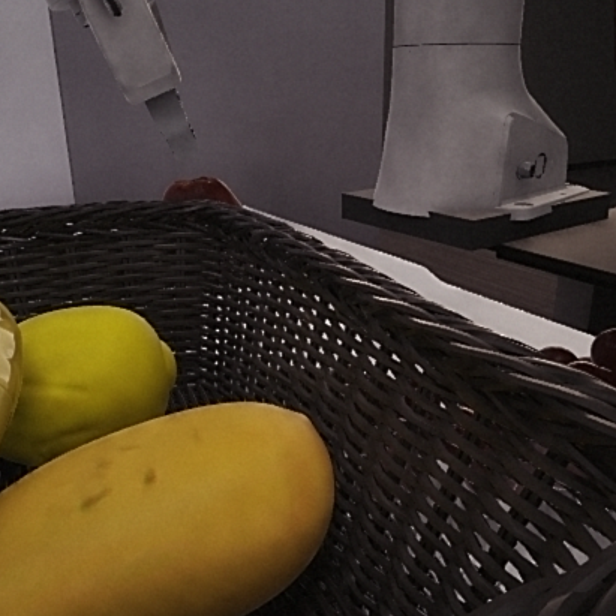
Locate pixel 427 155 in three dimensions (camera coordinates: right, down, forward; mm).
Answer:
(103, -131, 564)

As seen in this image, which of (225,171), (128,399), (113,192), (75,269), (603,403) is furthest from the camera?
(225,171)

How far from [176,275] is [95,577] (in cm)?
19.4

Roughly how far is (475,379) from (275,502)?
60 mm

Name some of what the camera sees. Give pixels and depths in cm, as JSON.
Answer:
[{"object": "orange-yellow mango", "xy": [228, 534], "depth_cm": 15.9}]

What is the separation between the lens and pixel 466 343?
0.504 feet

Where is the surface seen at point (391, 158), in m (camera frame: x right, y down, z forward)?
(0.076, -0.136, 0.594)

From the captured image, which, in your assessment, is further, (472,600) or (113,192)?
(113,192)

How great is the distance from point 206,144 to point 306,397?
2.173 ft

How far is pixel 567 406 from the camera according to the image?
126 mm

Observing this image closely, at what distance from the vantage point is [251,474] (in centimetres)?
17.0

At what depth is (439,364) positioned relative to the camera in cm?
16.5

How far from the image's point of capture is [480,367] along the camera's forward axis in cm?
15.0

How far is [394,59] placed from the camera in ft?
1.905

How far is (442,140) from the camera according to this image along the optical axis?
557 mm

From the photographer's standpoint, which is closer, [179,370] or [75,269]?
[75,269]

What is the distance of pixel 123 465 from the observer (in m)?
0.168

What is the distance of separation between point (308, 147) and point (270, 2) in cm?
19.0
